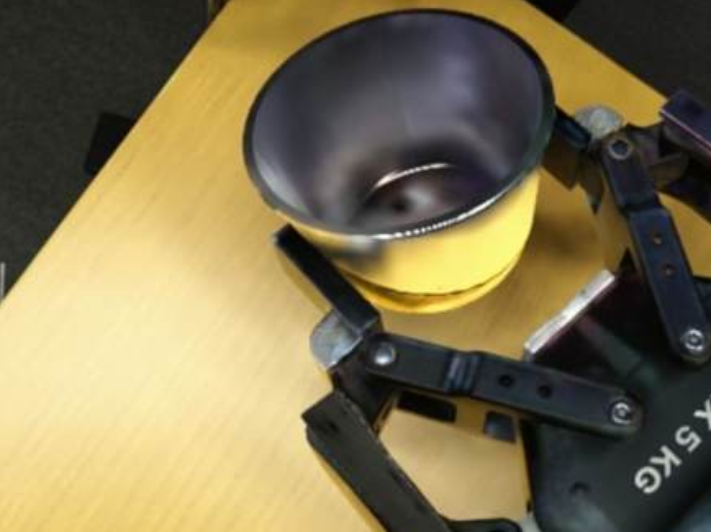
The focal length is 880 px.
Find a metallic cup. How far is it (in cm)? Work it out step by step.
Pixel: (456, 112)
Edge pixels: (310, 41), (524, 242)
Apparent size = √((524 − 310)² + (242 − 41)²) = 294 px
True size ≈ 8.1 cm
Depth = focal length × true size ÷ apparent size = 880 × 8.1 ÷ 294 = 24.2 cm
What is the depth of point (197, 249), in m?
0.304
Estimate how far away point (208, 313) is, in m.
0.301
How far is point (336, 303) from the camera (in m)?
0.217
